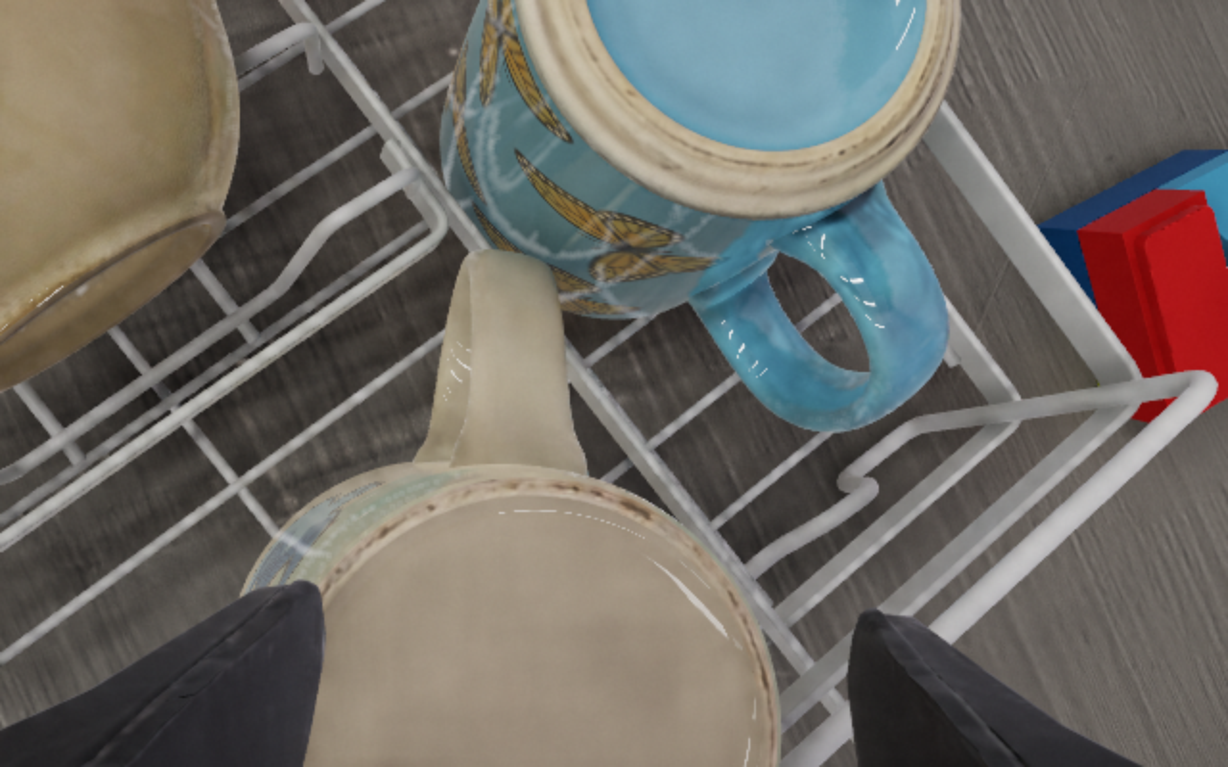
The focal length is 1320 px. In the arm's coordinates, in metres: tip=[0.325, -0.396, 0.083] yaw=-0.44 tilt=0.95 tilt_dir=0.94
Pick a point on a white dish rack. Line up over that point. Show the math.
White dish rack: pixel (428, 204)
Where the gripper would land: (508, 574)
Gap right in the image ≈ -0.003 m
Gap up in the image ≈ 0.081 m
Image right, in the arm's axes = (cos(yaw), sin(yaw)) = (cos(-0.44), sin(-0.44)) = (0.905, -0.426)
Image up, in the arm's axes = (-sin(yaw), cos(yaw)) = (0.426, 0.905)
Move = gap right * image right + gap up * image up = -0.003 * (0.905, -0.426) + 0.081 * (0.426, 0.905) = (0.032, 0.075) m
New position = tip + move = (0.325, -0.396) + (0.032, 0.075) = (0.357, -0.321) m
Distance to move = sqrt(0.032^2 + 0.075^2) = 0.082 m
Lined up before the move (within 0.02 m)? 0.082 >= 0.02, so no
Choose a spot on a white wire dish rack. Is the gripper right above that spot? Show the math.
White wire dish rack: pixel (985, 181)
Where the gripper would land: (508, 574)
Gap right in the image ≈ 0.119 m
Gap up in the image ≈ 0.088 m
Image right, in the arm's axes = (cos(yaw), sin(yaw)) = (cos(-0.44), sin(-0.44)) = (0.905, -0.426)
Image up, in the arm's axes = (-sin(yaw), cos(yaw)) = (0.426, 0.905)
Move = gap right * image right + gap up * image up = 0.119 * (0.905, -0.426) + 0.088 * (0.426, 0.905) = (0.145, 0.029) m
New position = tip + move = (0.325, -0.396) + (0.145, 0.029) = (0.470, -0.367) m
Distance to move = sqrt(0.145^2 + 0.029^2) = 0.148 m
Lined up (within 0.02 m)? 0.148 >= 0.02, so no
